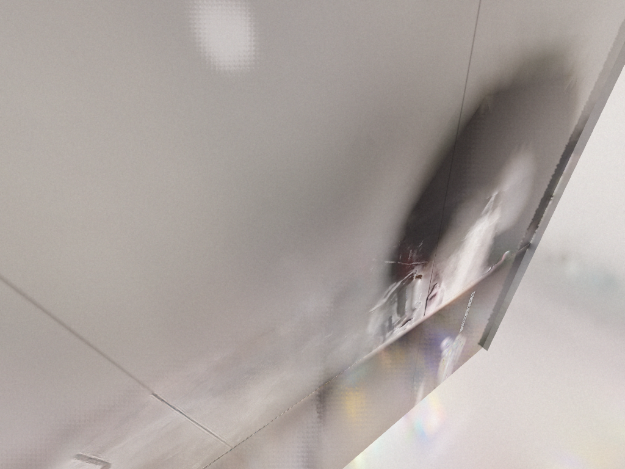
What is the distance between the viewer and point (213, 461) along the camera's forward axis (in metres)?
0.536

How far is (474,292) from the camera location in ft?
3.045

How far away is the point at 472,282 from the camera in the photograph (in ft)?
2.836

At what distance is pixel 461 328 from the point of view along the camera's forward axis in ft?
3.461
